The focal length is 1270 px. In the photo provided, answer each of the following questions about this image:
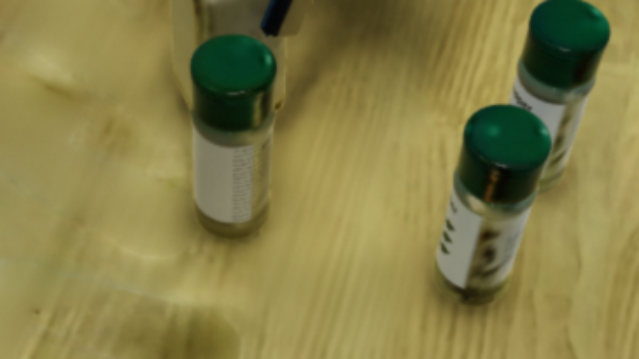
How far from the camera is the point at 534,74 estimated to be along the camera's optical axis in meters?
0.549

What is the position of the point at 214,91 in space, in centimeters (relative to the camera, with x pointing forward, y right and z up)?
(50.4, -4.2, 3.5)

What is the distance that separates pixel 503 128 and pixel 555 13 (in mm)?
73

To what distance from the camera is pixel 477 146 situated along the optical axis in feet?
1.620

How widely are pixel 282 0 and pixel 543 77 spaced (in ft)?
0.384

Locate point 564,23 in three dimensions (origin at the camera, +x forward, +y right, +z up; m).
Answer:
(0.540, 0.105, 0.067)

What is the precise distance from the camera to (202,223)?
1.894 ft

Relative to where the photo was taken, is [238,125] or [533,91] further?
[533,91]

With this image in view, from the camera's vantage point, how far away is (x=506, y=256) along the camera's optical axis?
538 mm

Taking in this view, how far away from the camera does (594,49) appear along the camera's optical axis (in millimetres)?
532

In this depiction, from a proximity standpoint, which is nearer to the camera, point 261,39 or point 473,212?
point 473,212

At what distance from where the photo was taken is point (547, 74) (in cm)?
54.4

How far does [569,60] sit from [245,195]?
151 millimetres

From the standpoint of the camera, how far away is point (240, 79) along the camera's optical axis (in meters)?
0.508

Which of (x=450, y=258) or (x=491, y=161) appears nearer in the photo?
(x=491, y=161)

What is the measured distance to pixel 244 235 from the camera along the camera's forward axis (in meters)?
0.577

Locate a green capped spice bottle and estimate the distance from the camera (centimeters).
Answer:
[221,181], 54.6 centimeters

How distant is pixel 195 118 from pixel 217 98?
0.027 m
